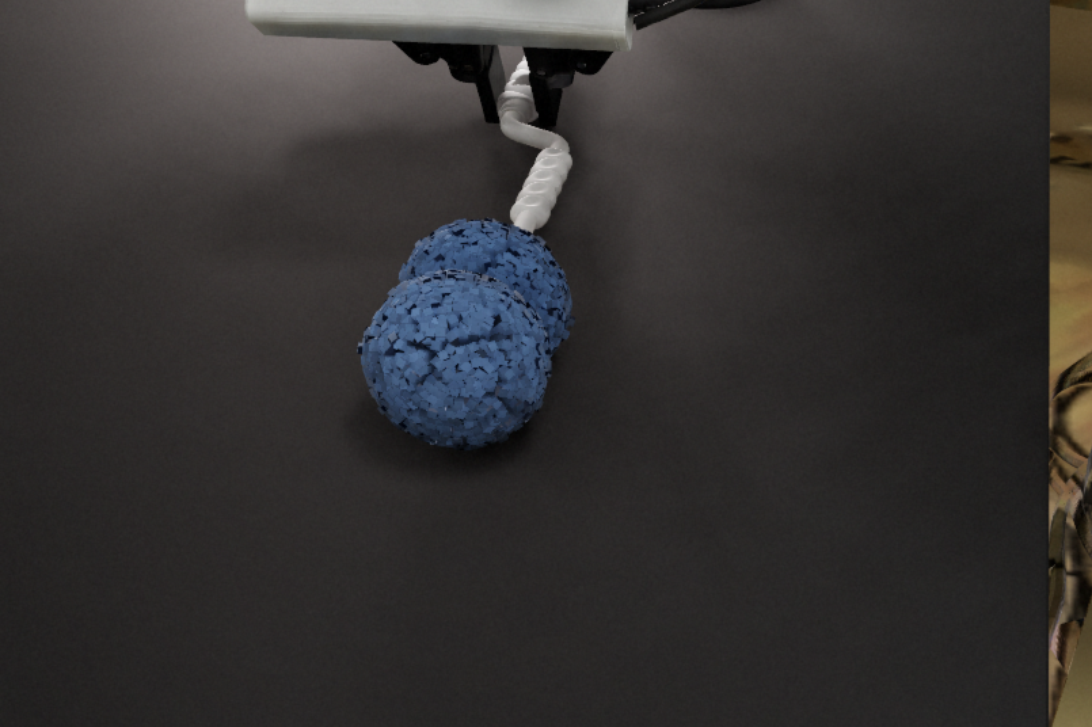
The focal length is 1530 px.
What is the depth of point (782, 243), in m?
0.640
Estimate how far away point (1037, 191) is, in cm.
68.2
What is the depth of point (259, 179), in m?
0.675
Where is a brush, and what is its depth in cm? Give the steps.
Location: (459, 305)
Opposite edges: (438, 229), (572, 306)
Size in pixels = √((572 - 438)² + (306 - 229)²) = 155 px
Physical size ≈ 5.4 cm
Distance = focal length × physical size / size in pixels = 1530 × 5.4 / 155 = 53.3 cm
